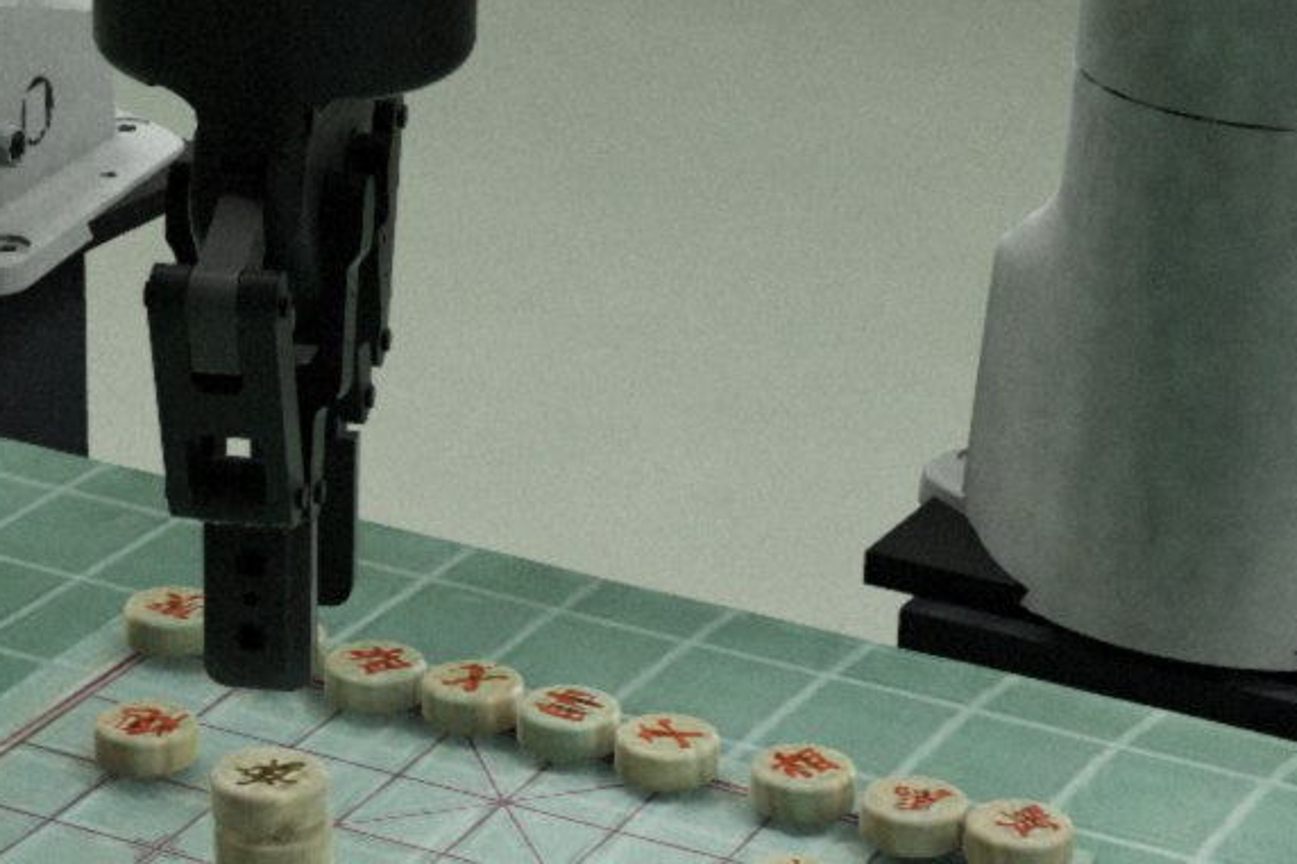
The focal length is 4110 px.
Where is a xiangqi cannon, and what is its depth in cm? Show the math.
Position in the image: (166, 724)
Opposite edges: (92, 738), (199, 738)
Size in the image = 199 - 92 = 107 px
True size ≈ 2.5 cm
Depth = focal length · true size / size in the image = 4110 · 2.5 / 107 = 96.0 cm
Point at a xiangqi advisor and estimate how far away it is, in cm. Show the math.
Position in the image: (640, 742)
Opposite edges: (614, 752), (718, 752)
Size in the image = 718 - 614 = 104 px
True size ≈ 2.5 cm
Depth = focal length · true size / size in the image = 4110 · 2.5 / 104 = 98.8 cm
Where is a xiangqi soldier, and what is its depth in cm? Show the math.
Position in the image: (268, 799)
Opposite edges: (210, 793), (328, 793)
Size in the image = 328 - 210 = 118 px
True size ≈ 2.5 cm
Depth = focal length · true size / size in the image = 4110 · 2.5 / 118 = 87.1 cm
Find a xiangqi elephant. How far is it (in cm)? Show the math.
Position in the image: (785, 797)
Opposite edges: (748, 784), (857, 784)
Size in the image = 857 - 748 = 109 px
True size ≈ 2.5 cm
Depth = focal length · true size / size in the image = 4110 · 2.5 / 109 = 94.3 cm
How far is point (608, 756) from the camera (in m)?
0.997
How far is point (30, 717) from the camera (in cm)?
100.6
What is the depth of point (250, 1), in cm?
76.3
